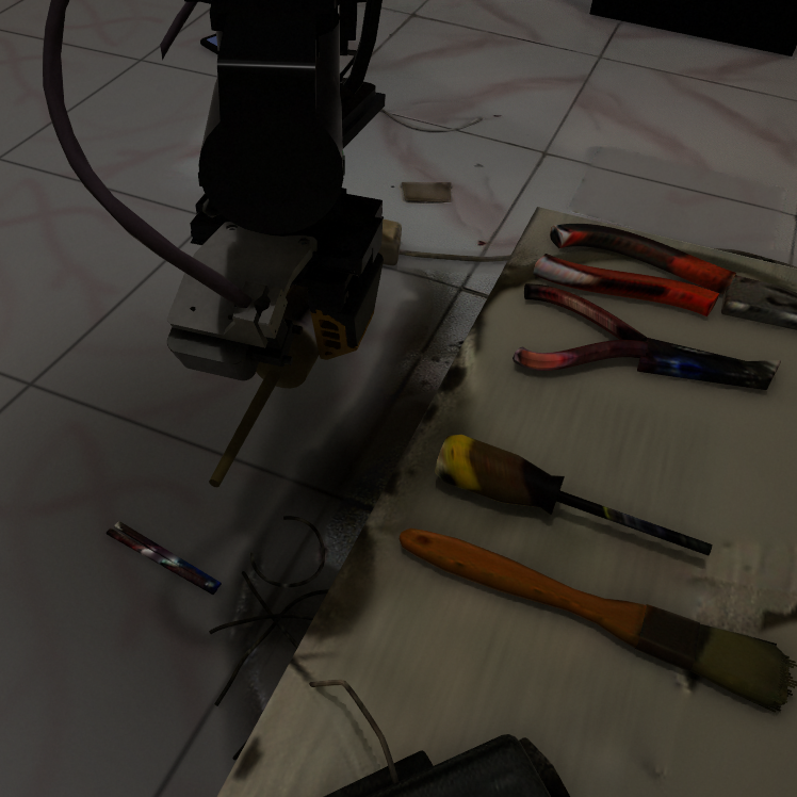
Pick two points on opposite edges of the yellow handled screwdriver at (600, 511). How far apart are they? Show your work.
True size ≈ 14.2 cm
Edges: (439, 453), (710, 552)
Size in pixels = √((710 - 439)² + (552 - 453)²) = 289 px
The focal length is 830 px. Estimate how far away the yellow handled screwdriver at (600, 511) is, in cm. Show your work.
Distance = focal length · true size / size in pixels = 830 · 14.2 / 289 = 40.8 cm
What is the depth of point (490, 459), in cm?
43.2
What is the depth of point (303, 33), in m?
0.315
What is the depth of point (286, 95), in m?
0.301
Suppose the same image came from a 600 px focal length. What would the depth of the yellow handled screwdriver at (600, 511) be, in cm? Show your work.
Distance = focal length · true size / size in pixels = 600 · 14.2 / 289 = 29.5 cm
